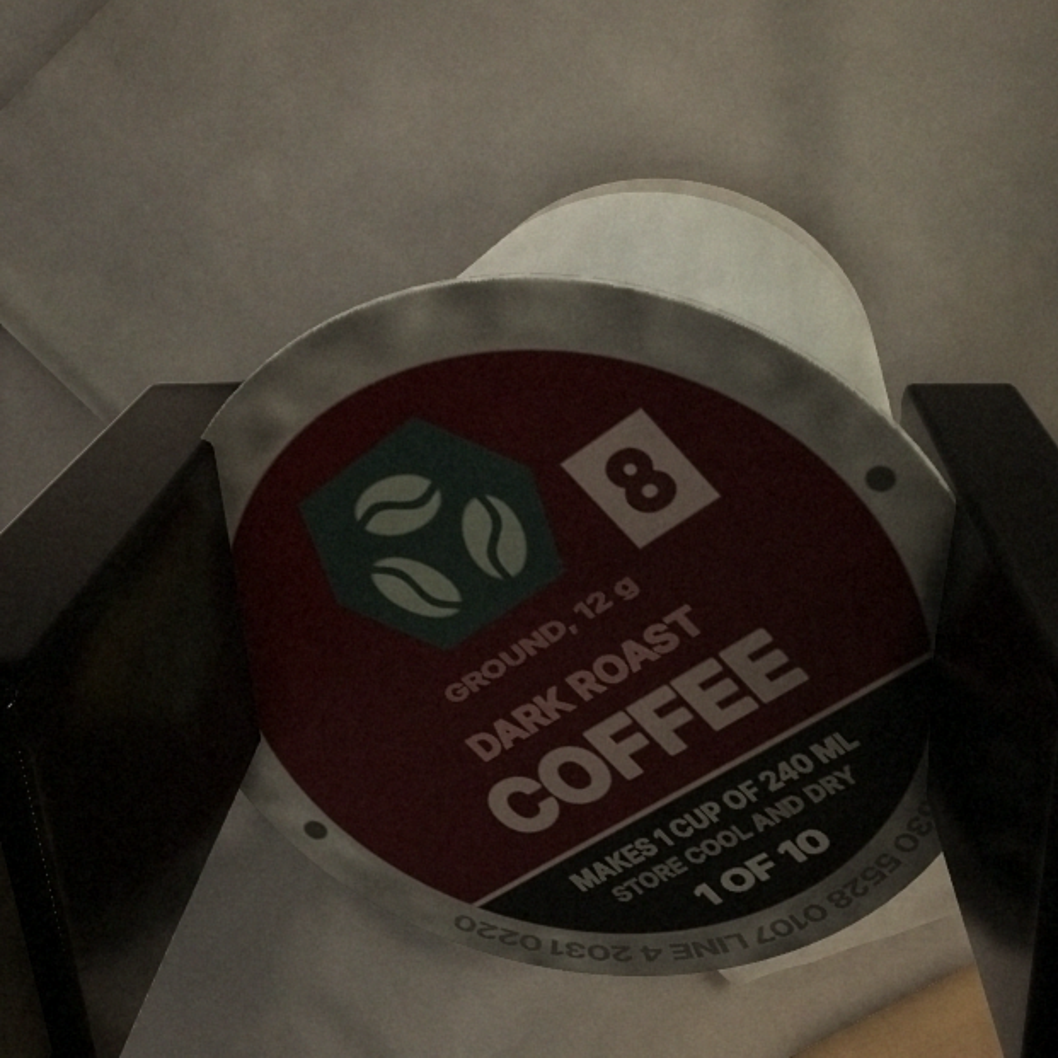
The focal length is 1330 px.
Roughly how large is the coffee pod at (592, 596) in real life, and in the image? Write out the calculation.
Actual size ≈ 5.4 cm
Endpoints: (548, 204), (635, 976)
Size in the image = sqrt((635 - 548)^2 + (976 - 204)^2) = 777 px
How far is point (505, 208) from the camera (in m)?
0.139
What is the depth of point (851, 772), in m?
0.079
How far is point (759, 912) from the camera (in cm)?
8.5
